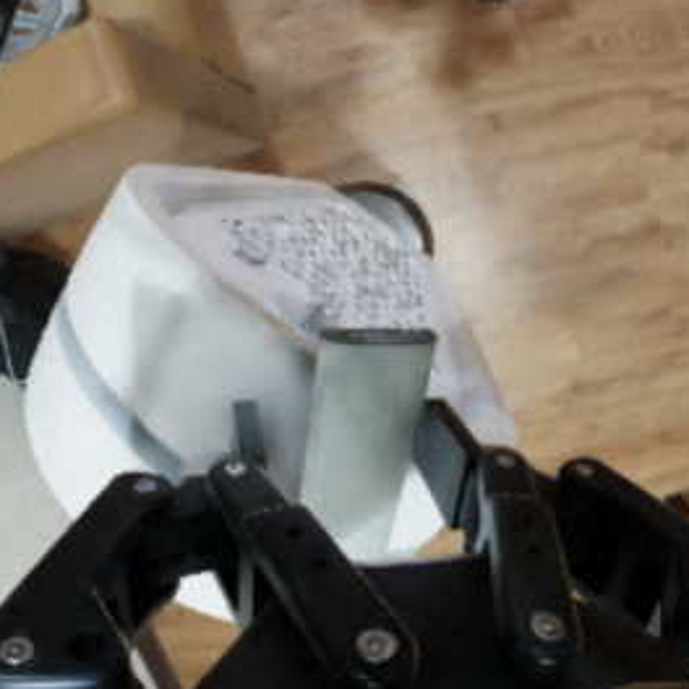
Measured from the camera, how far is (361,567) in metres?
0.096

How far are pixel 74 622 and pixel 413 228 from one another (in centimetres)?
82.9

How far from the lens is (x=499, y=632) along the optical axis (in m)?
0.077

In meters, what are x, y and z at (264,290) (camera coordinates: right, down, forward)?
(-0.031, -0.021, 0.231)

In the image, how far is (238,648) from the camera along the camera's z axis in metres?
0.076

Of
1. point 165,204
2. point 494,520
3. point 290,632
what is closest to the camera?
point 290,632

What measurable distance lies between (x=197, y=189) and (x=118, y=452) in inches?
6.11

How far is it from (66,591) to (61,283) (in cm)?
115.3

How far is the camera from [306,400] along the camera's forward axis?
165mm

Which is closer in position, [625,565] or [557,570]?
[557,570]

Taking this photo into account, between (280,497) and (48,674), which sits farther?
(280,497)

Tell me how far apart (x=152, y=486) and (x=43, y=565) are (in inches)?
1.17

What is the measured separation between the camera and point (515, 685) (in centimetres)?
7.0

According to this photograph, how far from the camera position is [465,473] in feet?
0.454

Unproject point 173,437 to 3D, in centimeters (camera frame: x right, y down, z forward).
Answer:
(-5.1, 2.8, 17.2)

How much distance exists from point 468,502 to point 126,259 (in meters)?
0.126

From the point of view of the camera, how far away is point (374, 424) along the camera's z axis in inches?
6.23

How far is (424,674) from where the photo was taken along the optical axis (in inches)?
2.85

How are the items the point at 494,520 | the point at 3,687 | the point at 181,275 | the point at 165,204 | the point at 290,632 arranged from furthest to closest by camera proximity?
1. the point at 165,204
2. the point at 181,275
3. the point at 494,520
4. the point at 290,632
5. the point at 3,687

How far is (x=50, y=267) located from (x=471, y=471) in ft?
3.775

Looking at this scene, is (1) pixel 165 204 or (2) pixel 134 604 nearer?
(2) pixel 134 604

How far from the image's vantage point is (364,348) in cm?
14.7

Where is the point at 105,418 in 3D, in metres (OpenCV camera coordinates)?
(-0.077, 0.024, 0.181)
